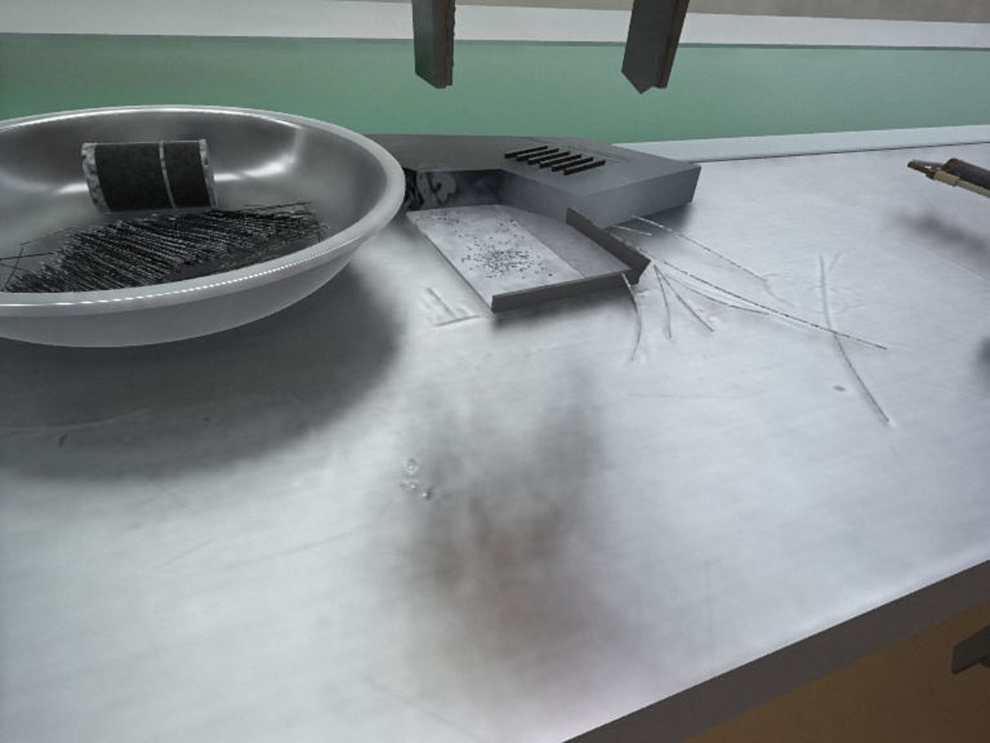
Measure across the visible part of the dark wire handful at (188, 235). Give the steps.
True span ≈ 6.2 cm
Endpoints: (118, 222), (253, 248)
Span in the image = √((253 - 118)² + (248 - 222)²) = 137 px
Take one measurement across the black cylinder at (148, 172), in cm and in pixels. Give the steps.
True span ≈ 3.0 cm
Endpoints: (148, 141), (150, 209)
Span in the image = √((150 - 148)² + (209 - 141)²) = 68 px
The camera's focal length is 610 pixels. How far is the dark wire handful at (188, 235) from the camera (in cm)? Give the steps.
Distance = focal length · true span / span in the image = 610 · 6.2 / 137 = 27.6 cm
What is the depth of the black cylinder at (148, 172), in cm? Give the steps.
Distance = focal length · true span / span in the image = 610 · 3.0 / 68 = 26.9 cm
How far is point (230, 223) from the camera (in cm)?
27.0
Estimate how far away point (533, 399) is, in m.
0.20
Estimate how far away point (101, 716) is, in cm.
11.6
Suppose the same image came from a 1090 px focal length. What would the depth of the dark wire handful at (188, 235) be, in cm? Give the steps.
Distance = focal length · true span / span in the image = 1090 · 6.2 / 137 = 49.3 cm
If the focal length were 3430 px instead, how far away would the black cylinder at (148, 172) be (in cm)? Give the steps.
Distance = focal length · true span / span in the image = 3430 · 3.0 / 68 = 151.3 cm
